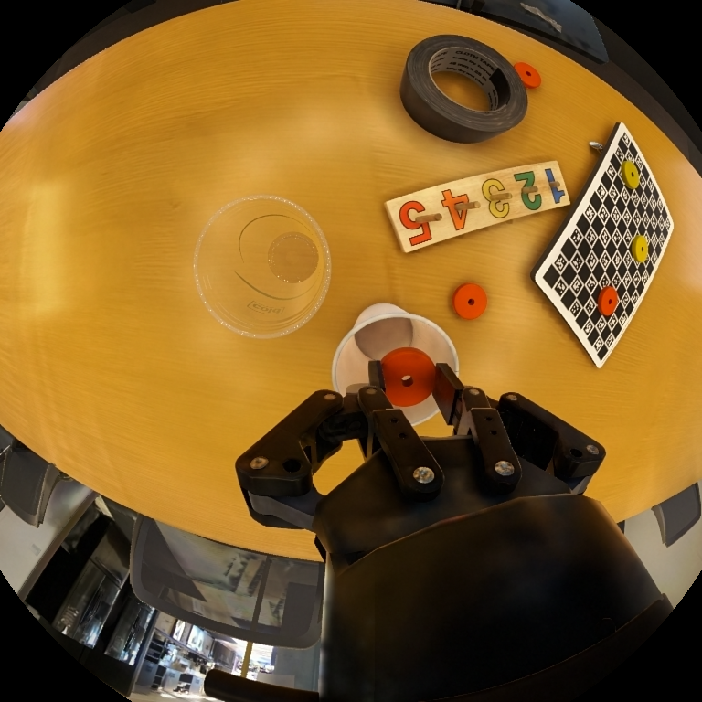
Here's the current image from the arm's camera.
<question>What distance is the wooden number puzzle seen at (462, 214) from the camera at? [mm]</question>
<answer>In this image, the depth of the wooden number puzzle seen at (462, 214) is roughly 238 mm.</answer>
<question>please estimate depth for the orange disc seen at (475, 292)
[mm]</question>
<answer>In camera coordinates, the orange disc seen at (475, 292) has a depth of 266 mm.</answer>
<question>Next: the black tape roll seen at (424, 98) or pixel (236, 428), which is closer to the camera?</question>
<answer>When the black tape roll seen at (424, 98) and pixel (236, 428) are compared by distance to the camera, the closer is the black tape roll seen at (424, 98).</answer>
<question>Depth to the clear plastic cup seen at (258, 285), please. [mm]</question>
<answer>The clear plastic cup seen at (258, 285) is at a depth of 238 mm.</answer>
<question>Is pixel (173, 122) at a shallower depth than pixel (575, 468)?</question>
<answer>No.</answer>
